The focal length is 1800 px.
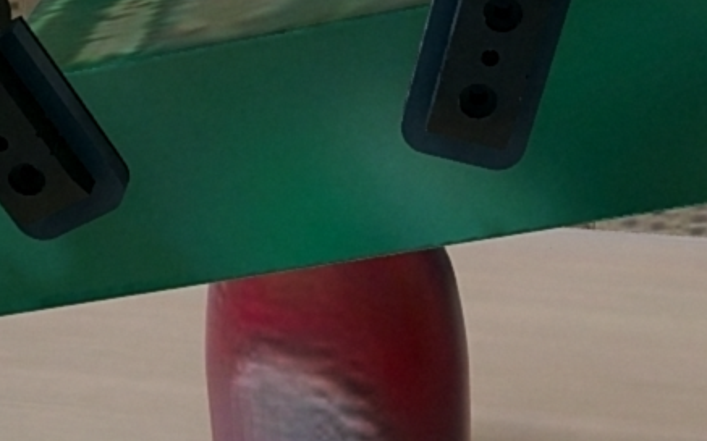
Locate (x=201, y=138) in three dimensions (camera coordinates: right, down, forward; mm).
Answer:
(-27, -15, 325)

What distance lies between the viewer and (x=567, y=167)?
32.0cm

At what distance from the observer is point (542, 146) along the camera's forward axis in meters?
0.319

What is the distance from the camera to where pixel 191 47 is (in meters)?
0.317

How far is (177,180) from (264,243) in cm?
2.0

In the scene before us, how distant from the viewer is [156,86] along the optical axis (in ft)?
1.051

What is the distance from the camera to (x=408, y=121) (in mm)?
310

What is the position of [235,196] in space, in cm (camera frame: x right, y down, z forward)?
(-2.1, -0.4, 33.0)

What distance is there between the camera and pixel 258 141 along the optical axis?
32.4cm

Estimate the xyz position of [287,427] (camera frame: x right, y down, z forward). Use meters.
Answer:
(-0.020, 0.062, 0.543)

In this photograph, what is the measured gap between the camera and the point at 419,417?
0.537m

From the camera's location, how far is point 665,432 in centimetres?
61.9

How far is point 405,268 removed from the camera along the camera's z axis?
525 millimetres

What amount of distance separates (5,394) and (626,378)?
228 millimetres
